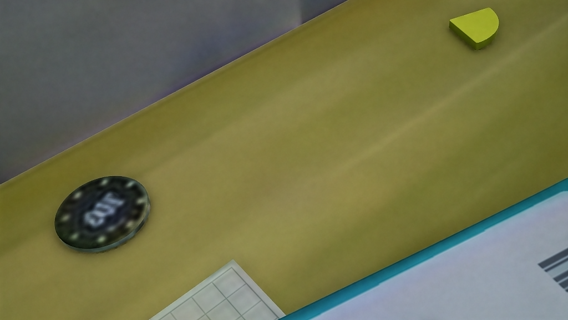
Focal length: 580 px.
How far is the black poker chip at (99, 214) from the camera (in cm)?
23.4
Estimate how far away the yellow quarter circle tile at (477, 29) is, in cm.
29.7
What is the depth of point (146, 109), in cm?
29.6
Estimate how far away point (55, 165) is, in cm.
27.2
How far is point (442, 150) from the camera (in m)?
0.254
